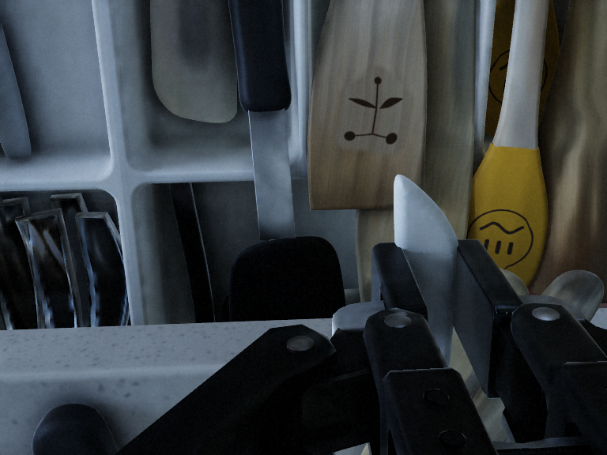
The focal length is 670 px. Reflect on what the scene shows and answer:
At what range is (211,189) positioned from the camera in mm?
398

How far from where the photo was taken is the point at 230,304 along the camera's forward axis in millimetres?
360

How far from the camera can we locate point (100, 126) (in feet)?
1.252

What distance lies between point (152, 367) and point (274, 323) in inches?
2.31

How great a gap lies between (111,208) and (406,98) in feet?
0.603

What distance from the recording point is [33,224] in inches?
14.74

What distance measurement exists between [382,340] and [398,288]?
2.4 cm

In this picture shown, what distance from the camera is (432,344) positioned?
0.115 m

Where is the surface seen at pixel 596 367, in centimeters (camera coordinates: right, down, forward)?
(4.4, 2.1, 10.0)

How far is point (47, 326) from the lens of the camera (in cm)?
39.6

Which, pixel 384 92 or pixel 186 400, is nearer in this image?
pixel 186 400

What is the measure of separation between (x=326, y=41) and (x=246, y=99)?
0.049m

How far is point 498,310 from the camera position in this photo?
0.434 ft

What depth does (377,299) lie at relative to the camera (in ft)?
0.514

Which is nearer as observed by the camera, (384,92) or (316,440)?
(316,440)

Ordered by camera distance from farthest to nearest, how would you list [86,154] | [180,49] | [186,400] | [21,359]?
[86,154]
[180,49]
[21,359]
[186,400]

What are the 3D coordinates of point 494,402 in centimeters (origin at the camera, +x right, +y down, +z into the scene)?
(7.7, 7.1, 27.2)

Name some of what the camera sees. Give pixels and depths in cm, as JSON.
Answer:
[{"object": "black handled utensil", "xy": [261, 270], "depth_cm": 35.7}]
